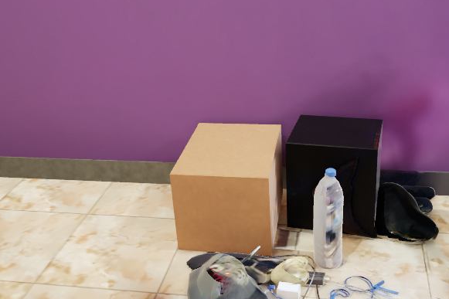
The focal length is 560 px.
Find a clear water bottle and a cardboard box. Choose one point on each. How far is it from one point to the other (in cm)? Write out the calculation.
Clear water bottle: pixel (331, 220), depth ≈ 171.2 cm
Cardboard box: pixel (232, 216), depth ≈ 182.9 cm
Difference across the image ≈ 30.2 cm
Depth difference = 182.9 - 171.2 = 11.7 cm
Straight-line distance = √(difference across the image² + depth difference²) = √(30.2² + 11.7²) = 32.4 cm
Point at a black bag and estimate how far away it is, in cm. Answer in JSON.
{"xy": [396, 220], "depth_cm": 189.8}
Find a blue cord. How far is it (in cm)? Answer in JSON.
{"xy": [331, 293], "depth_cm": 166.3}
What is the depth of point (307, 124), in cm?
201.2
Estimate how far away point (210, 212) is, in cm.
183.9
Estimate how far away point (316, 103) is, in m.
2.113
